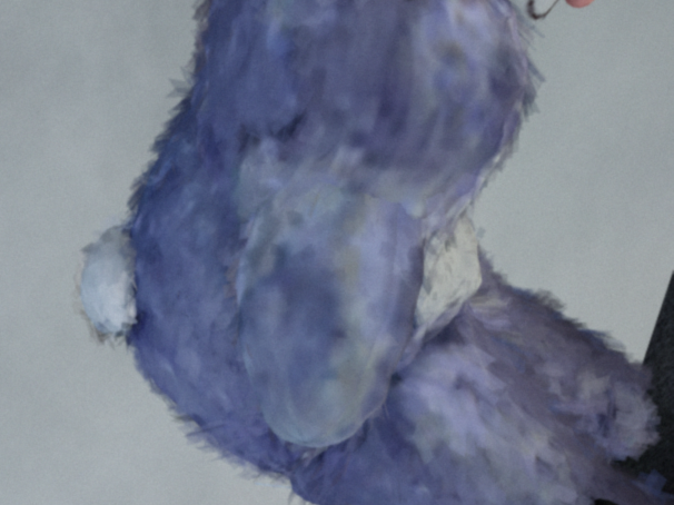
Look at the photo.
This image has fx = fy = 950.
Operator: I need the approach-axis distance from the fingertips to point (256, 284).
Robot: 11.2cm.
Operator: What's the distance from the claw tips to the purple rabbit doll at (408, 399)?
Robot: 14.5cm.
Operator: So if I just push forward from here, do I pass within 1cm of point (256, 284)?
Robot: No.
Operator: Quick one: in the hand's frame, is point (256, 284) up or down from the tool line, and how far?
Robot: Down 3.2cm.
